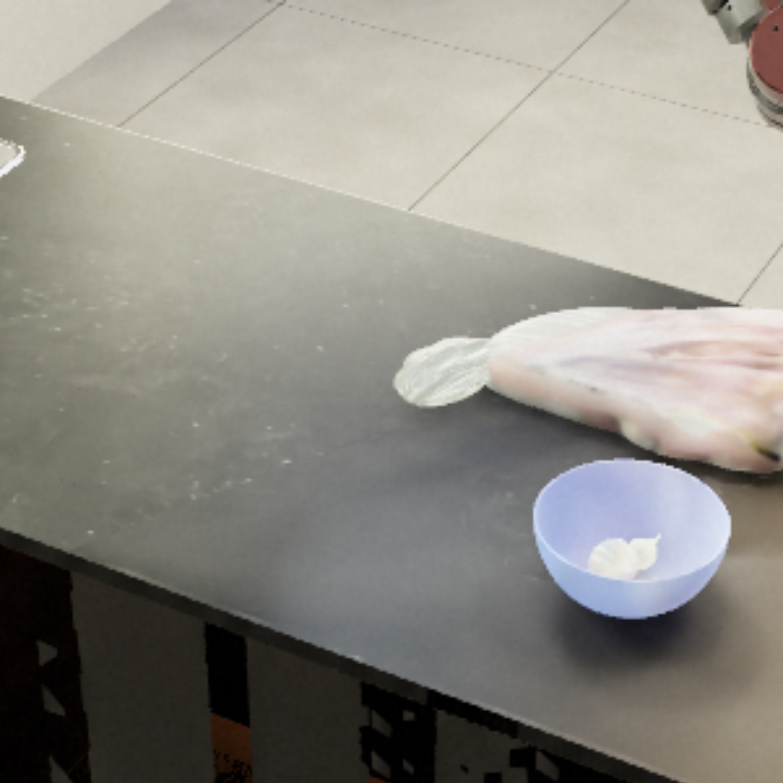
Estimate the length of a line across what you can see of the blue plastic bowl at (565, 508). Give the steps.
True size ~ 15.3 cm
Edge pixels: (536, 539), (728, 539)
Apparent size = 728 - 536 = 192 px
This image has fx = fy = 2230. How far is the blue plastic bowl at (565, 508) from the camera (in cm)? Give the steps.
Depth = focal length * true size / apparent size = 2230 * 15.3 / 192 = 177.7 cm
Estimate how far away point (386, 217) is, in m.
2.21
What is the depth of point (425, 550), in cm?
179.6
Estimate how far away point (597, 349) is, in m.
1.95
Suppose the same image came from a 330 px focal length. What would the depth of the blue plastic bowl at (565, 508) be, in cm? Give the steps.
Depth = focal length * true size / apparent size = 330 * 15.3 / 192 = 26.3 cm
